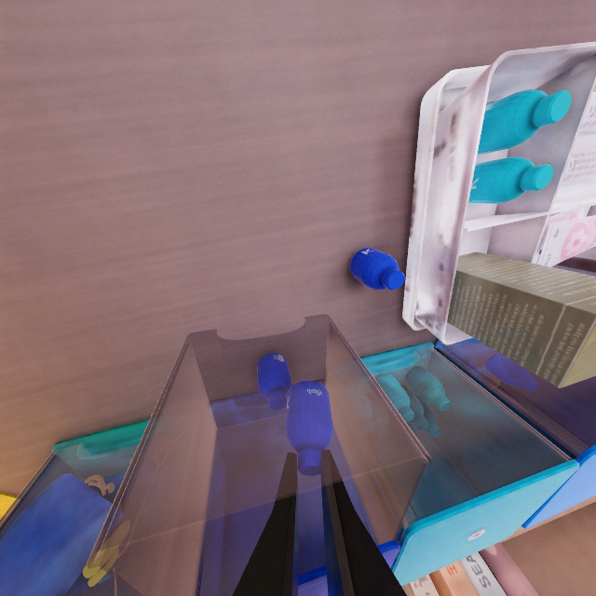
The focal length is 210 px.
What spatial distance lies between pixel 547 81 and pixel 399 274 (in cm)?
14.1

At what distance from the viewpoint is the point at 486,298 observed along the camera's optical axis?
0.14m

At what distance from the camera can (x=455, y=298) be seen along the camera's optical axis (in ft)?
0.52

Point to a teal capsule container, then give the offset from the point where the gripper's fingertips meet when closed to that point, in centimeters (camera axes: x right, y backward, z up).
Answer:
(503,116), offset (10.7, -0.9, 19.0)

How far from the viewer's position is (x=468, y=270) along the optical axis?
0.15 meters

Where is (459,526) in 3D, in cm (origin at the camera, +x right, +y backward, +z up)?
(9.4, -12.2, -13.3)

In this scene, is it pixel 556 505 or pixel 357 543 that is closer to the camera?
pixel 357 543

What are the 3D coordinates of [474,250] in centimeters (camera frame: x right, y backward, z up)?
(15.1, -17.9, 4.0)

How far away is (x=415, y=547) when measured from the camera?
119mm

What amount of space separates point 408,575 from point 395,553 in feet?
0.23

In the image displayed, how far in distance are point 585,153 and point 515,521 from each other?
0.898 feet

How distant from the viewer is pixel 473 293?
144mm

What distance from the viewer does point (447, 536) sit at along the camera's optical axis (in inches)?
4.96

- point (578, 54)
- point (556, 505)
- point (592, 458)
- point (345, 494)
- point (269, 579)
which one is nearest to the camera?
point (269, 579)

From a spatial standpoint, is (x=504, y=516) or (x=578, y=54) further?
(x=504, y=516)

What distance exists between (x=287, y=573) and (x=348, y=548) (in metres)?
0.02

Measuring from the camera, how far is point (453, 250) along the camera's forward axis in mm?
135

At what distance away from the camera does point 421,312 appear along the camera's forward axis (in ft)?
0.61
